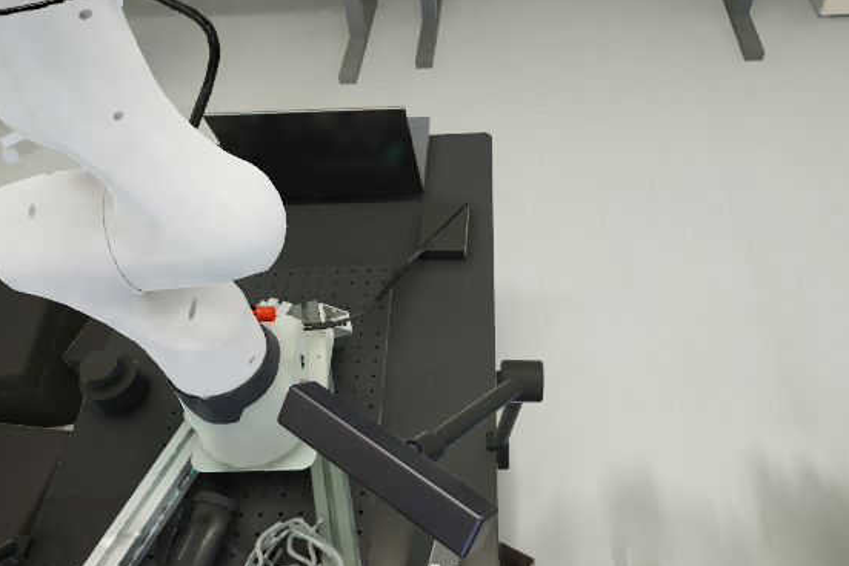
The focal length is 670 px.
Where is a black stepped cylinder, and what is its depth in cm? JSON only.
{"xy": [103, 379], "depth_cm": 90.5}
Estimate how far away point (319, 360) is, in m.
0.892
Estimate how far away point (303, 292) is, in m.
1.054
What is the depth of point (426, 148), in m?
1.248
